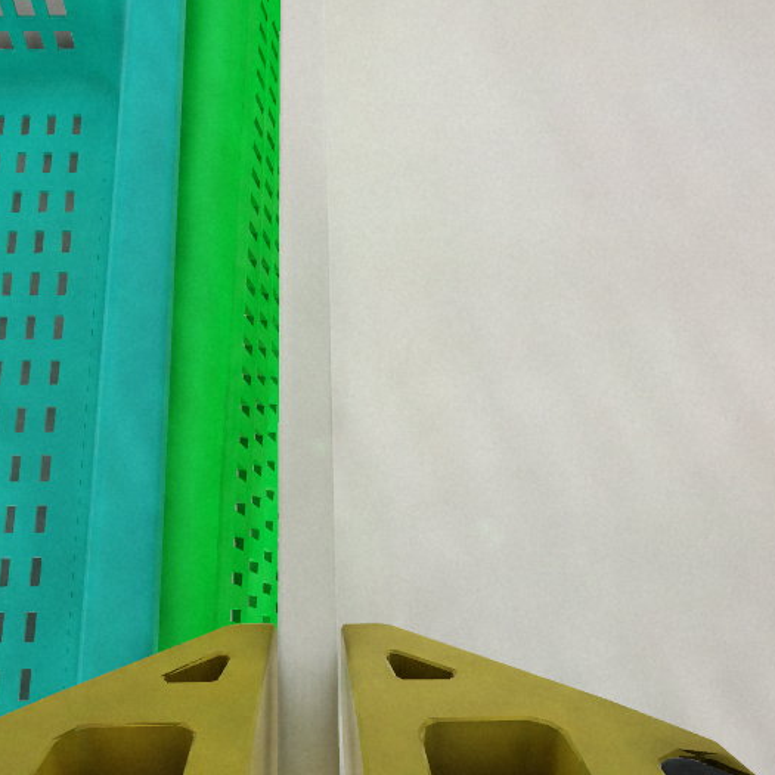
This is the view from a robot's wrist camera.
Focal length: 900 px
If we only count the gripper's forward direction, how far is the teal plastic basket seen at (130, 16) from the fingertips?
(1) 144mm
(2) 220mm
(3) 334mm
1
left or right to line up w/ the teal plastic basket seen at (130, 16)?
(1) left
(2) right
1
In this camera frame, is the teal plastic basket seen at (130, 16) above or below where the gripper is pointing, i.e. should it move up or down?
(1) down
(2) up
2
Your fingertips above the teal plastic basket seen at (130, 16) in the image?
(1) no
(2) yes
1
